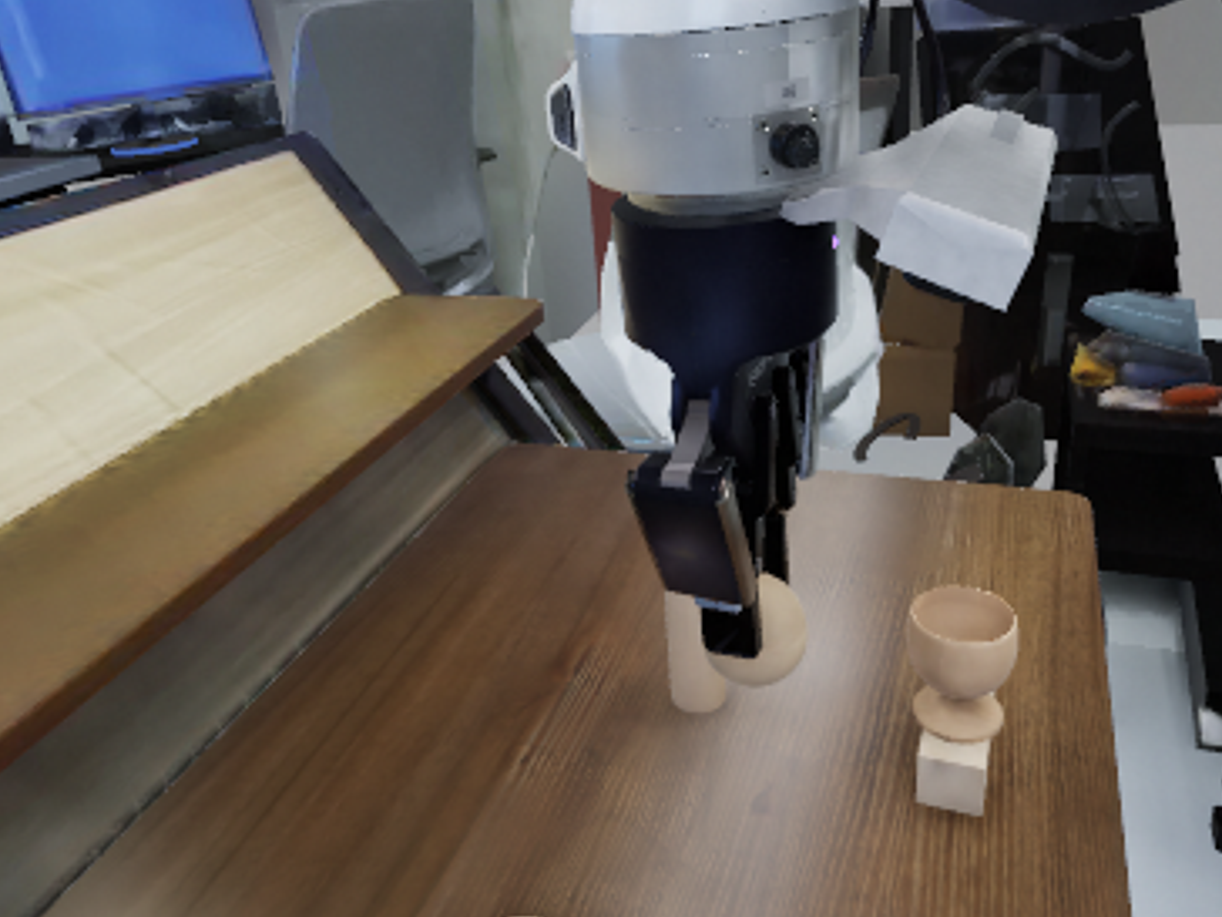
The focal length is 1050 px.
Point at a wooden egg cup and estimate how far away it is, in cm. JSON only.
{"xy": [971, 629], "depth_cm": 49.7}
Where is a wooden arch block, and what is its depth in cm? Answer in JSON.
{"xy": [958, 791], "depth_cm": 47.8}
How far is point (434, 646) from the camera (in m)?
0.635
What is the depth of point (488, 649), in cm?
62.7
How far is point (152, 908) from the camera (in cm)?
47.2
